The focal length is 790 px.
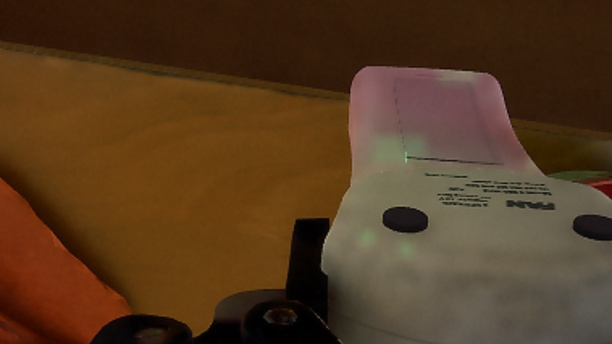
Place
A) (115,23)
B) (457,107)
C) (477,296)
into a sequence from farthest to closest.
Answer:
(115,23) > (457,107) > (477,296)

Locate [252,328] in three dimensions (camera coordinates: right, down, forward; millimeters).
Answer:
(-8, 23, 115)

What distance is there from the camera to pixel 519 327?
12.9 centimetres

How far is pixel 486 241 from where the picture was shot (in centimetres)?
13.4

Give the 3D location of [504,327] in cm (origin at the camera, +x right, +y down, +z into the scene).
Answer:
(3.2, 2.5, 12.9)

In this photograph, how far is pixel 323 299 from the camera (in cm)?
12.9

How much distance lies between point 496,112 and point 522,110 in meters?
0.366

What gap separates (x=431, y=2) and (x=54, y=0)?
26.0cm

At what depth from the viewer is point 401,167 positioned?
175 millimetres

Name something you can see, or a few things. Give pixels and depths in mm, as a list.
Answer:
- white handheld gadget (457, 291): 128 mm

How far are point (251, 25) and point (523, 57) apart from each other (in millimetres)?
193

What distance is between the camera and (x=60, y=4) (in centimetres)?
54.5

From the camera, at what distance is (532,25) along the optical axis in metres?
0.550

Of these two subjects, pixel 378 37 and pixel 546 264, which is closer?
pixel 546 264

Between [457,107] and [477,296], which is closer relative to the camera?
[477,296]

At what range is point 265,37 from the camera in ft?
1.809

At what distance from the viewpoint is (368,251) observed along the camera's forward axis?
0.132 metres

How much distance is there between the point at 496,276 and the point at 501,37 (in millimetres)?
451
